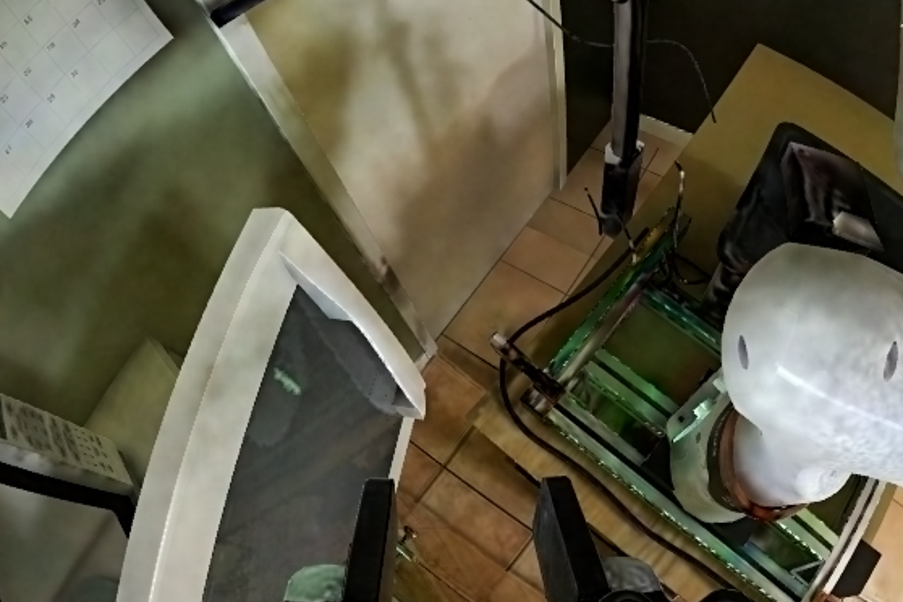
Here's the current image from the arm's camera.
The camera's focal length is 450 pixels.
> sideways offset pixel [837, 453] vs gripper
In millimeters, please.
187 right
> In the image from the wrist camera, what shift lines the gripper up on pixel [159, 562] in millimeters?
124 left / 65 down
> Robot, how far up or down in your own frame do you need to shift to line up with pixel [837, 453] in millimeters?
28 down
